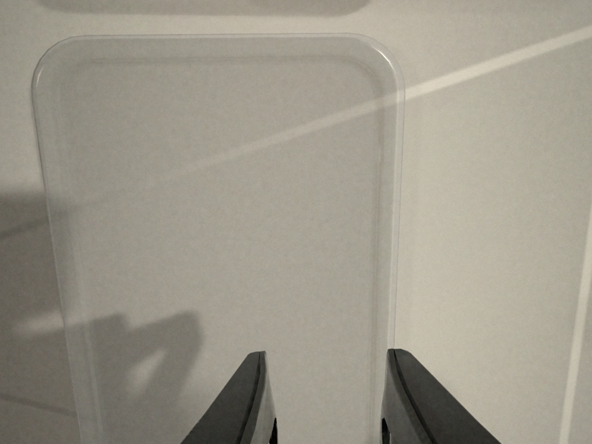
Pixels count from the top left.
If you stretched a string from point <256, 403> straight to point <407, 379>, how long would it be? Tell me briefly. I'd say 2.5 cm.
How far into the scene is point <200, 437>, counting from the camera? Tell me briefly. It's 6.7 cm away.
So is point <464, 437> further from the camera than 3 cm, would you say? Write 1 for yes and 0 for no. 1
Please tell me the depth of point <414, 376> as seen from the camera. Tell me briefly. About 8.5 cm.
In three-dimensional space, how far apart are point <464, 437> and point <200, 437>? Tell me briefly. Best guess: 3.3 cm.
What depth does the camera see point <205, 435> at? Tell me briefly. Roughly 6.8 cm from the viewpoint.
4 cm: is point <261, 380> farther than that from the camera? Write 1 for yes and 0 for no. 1
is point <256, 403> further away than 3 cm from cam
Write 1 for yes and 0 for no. 1
